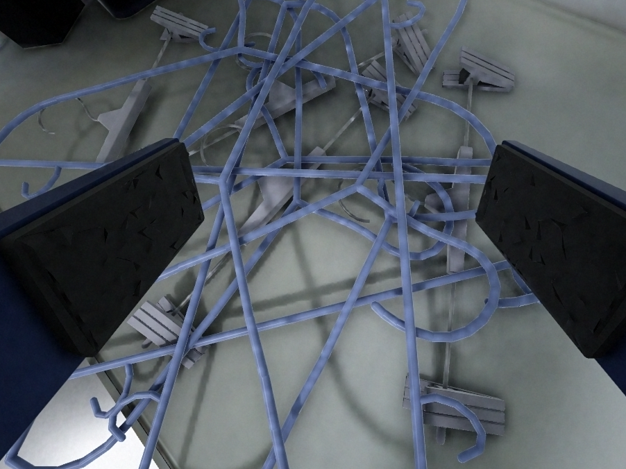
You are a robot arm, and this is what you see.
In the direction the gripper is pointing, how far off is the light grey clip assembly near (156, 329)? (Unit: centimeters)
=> 5.0 cm
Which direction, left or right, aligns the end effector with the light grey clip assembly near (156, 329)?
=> left
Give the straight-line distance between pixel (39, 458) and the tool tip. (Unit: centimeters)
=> 41.9 cm
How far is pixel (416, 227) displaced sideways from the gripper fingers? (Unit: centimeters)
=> 4.7 cm right
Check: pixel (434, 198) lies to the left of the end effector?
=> no
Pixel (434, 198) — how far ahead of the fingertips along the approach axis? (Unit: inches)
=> 4.1 in
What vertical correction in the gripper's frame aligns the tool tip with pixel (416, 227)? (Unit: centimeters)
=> 5.8 cm down
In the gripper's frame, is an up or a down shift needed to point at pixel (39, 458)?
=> down
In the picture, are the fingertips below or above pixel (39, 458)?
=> above
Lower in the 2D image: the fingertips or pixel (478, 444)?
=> pixel (478, 444)
